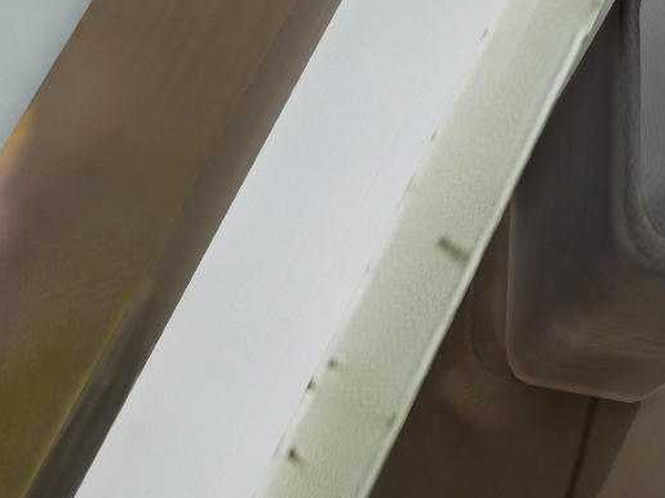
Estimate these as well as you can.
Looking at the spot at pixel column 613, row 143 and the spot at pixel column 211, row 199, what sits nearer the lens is the spot at pixel column 211, row 199.
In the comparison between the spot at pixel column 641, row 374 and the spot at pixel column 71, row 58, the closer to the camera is the spot at pixel column 71, row 58.
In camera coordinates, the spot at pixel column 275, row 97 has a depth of 19.6 cm.
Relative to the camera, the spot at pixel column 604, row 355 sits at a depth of 34.7 cm.
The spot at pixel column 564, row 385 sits 41.1 cm from the camera.
